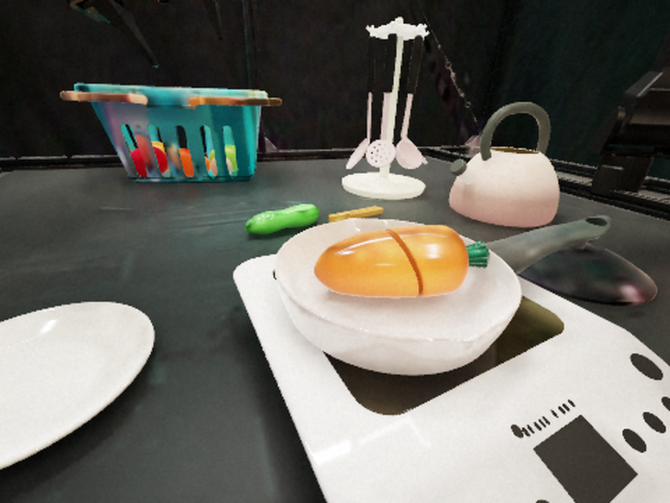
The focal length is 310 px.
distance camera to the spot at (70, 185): 17.5 inches
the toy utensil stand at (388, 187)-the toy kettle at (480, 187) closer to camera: the toy kettle
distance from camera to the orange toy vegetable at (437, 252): 5.3 inches
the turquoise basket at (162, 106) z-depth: 15.5 inches
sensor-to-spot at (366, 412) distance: 3.9 inches
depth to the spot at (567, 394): 4.3 inches
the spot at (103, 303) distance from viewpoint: 7.1 inches
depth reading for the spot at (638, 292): 8.7 inches
